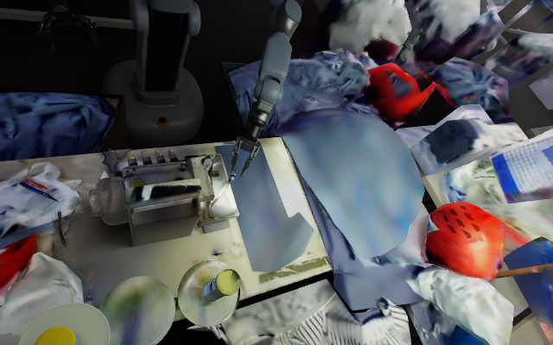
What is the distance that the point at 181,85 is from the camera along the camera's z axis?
188.7 cm

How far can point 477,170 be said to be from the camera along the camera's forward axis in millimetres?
1399

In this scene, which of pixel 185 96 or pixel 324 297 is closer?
pixel 324 297

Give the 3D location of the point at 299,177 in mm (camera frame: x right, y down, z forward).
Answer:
(95, 20, 1241)

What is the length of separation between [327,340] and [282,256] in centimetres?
36.1

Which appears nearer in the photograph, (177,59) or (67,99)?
(67,99)

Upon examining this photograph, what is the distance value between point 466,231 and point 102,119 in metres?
1.55

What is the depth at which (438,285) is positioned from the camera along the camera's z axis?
3.655ft

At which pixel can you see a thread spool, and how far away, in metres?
(219, 286), 0.560 metres

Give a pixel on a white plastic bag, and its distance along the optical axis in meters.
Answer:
[492, 307], 0.969 meters

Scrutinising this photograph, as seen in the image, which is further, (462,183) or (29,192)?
(462,183)

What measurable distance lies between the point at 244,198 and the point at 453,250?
0.83 meters

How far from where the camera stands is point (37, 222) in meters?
0.83

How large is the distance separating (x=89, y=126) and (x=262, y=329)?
1.04 metres

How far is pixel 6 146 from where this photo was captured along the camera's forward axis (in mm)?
1072

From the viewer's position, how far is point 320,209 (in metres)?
1.20

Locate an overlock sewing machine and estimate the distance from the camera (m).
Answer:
[174,189], 0.706 m

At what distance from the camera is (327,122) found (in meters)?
1.36

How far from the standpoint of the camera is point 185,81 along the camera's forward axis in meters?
1.92

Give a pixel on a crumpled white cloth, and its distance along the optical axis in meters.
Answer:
(14, 204), 0.822 meters

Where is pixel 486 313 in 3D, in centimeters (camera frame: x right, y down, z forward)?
(68.1, 45.9, 97.4)
